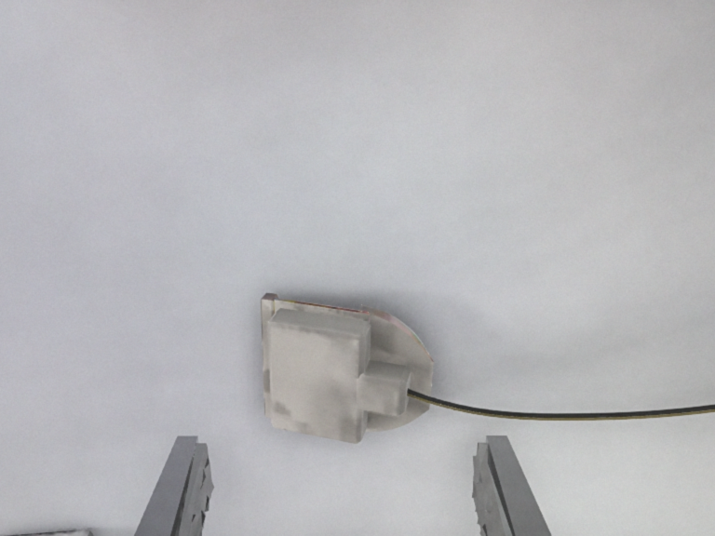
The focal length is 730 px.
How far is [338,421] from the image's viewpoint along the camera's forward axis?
17.5 centimetres

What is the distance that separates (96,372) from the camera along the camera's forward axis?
18.5cm

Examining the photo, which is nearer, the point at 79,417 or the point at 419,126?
the point at 419,126

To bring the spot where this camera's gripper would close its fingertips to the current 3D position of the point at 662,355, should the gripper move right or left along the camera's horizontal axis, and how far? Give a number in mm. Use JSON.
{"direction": "right", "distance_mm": 81}

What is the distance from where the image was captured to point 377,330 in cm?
17.0

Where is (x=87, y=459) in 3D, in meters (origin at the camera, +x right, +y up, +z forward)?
(-0.074, -0.052, 0.197)

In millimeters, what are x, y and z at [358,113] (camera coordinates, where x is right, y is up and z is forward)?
(0, 33, 158)

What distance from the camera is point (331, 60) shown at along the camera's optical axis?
15.3cm

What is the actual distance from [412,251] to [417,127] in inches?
1.17

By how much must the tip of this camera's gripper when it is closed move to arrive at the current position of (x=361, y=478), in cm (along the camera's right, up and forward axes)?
(0.4, -1.5, 4.4)

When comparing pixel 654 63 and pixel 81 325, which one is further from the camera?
pixel 81 325

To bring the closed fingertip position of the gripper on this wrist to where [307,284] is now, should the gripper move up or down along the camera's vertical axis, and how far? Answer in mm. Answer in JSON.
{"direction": "up", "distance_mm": 40}

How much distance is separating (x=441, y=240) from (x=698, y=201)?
59 millimetres

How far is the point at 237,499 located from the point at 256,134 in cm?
10.5

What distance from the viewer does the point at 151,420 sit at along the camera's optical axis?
0.629ft

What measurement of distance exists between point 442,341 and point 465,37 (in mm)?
74

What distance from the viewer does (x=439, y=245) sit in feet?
0.563

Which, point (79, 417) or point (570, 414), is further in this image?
point (79, 417)

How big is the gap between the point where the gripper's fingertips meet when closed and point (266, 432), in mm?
42

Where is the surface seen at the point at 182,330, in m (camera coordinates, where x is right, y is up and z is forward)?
(-0.044, -0.016, 0.180)

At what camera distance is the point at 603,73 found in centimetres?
15.5

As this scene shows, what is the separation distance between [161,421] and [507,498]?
9.7 cm

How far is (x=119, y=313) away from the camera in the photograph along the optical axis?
0.583ft

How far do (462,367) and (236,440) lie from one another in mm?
64

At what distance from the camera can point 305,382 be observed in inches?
6.78
